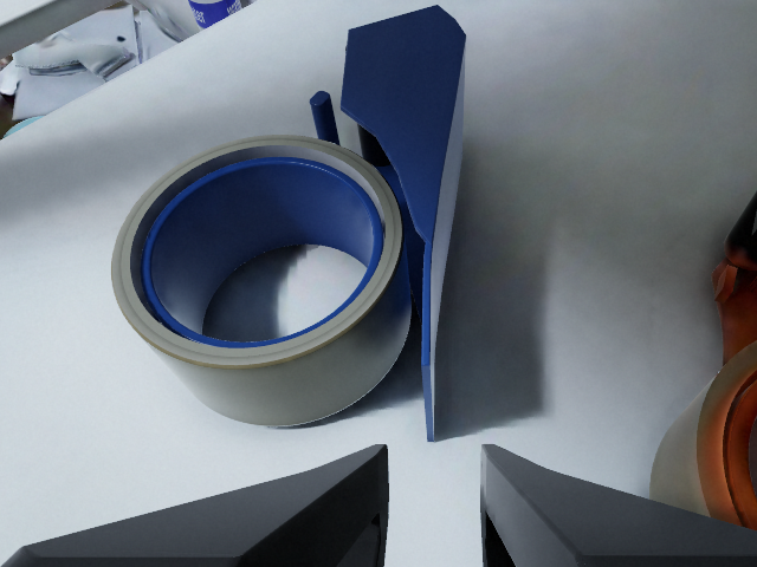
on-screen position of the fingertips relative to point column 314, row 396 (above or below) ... Below
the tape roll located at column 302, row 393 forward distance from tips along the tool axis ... 6.4 cm
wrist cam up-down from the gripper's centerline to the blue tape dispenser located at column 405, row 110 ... 7.4 cm up
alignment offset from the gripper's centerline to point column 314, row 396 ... 3.8 cm to the left, 1.3 cm down
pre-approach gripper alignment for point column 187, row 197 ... 8.3 cm to the left, 4.6 cm up
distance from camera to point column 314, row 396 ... 18.8 cm
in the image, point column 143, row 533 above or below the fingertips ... Below
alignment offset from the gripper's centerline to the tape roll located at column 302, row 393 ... 4.1 cm to the left, 1.0 cm down
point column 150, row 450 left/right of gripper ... Left
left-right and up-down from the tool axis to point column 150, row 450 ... 9.6 cm to the left, 3.6 cm down
